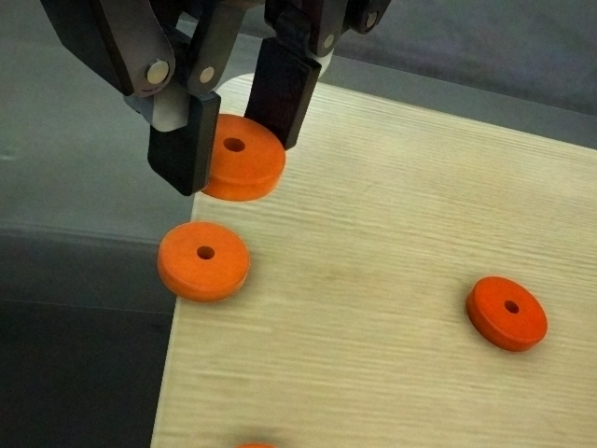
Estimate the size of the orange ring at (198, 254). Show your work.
Actual size ≈ 3.7 cm
Opposite edges: (157, 261), (249, 261)
Apparent size = 249 - 157 = 92 px
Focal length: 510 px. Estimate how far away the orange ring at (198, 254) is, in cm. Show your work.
Depth = focal length × actual size / apparent size = 510 × 3.7 / 92 = 20.5 cm
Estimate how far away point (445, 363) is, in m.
0.217
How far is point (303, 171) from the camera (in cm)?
28.2
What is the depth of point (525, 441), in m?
0.202
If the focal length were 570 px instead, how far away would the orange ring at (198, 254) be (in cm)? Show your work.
Depth = focal length × actual size / apparent size = 570 × 3.7 / 92 = 22.9 cm
